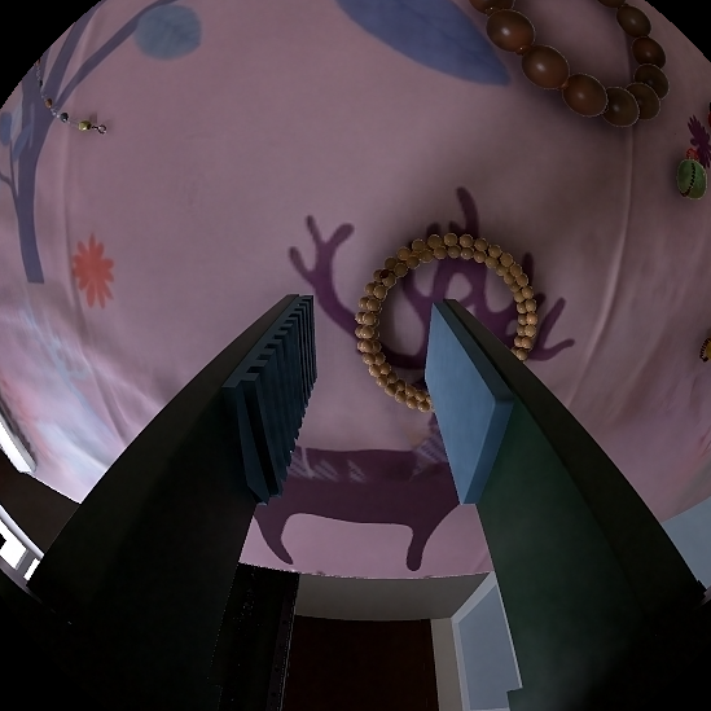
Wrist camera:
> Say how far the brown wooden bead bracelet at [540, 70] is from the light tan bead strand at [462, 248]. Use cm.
Approximately 7 cm.
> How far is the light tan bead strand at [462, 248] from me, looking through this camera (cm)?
The camera is 9 cm from the light tan bead strand at [462, 248].
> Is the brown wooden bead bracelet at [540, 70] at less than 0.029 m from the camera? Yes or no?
No
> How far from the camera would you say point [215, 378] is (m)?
I'd estimate 0.04 m.
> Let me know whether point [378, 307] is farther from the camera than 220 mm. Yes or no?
No
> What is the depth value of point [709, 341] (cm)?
About 9 cm from the camera.
